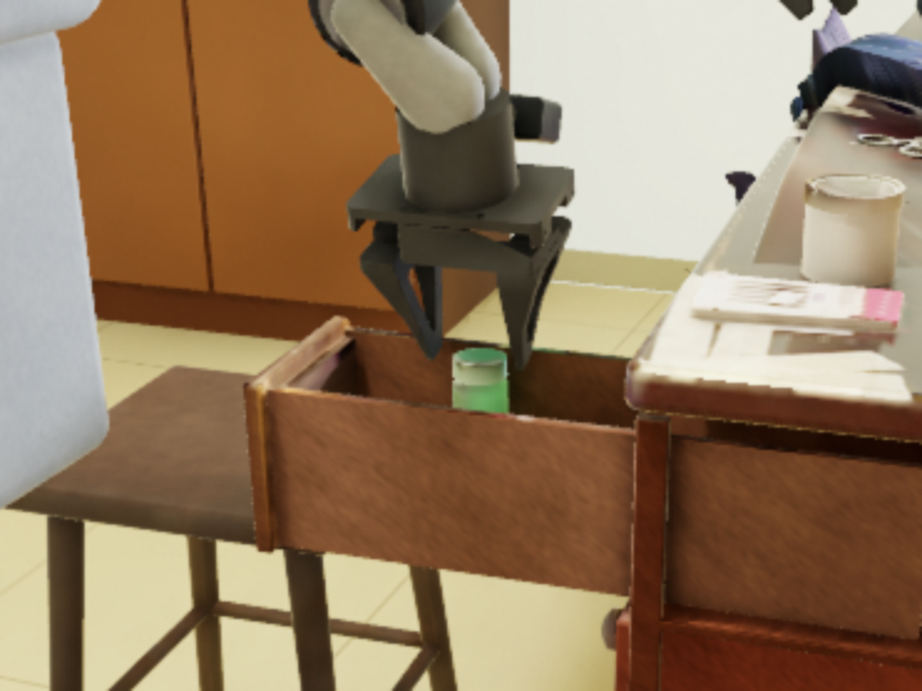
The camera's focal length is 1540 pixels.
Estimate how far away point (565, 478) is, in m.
0.763
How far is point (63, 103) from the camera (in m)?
0.944
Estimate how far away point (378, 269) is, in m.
0.773
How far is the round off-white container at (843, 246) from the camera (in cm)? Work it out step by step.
Real size ≈ 5.0 cm
Edge pixels: (802, 244), (897, 249)
Size in pixels = √((897 − 802)² + (249 − 244)²) = 95 px
Depth = focal length × real size ÷ size in pixels = 1540 × 5.0 ÷ 95 = 81.1 cm
